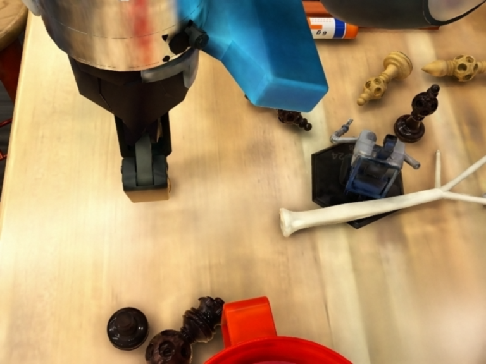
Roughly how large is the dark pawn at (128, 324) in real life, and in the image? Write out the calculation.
Actual size: about 3.1 cm
Edge pixels: (128, 307), (128, 350)
Size in the image = 350 - 307 = 43 px
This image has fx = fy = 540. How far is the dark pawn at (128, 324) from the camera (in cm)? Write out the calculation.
Distance = focal length * actual size / size in the image = 540 * 3.1 / 43 = 38.9 cm
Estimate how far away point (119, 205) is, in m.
0.449
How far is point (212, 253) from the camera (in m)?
0.437
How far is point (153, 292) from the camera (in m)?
0.417
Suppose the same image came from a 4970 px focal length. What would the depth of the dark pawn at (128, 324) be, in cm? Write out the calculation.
Distance = focal length * actual size / size in the image = 4970 * 3.1 / 43 = 358.3 cm
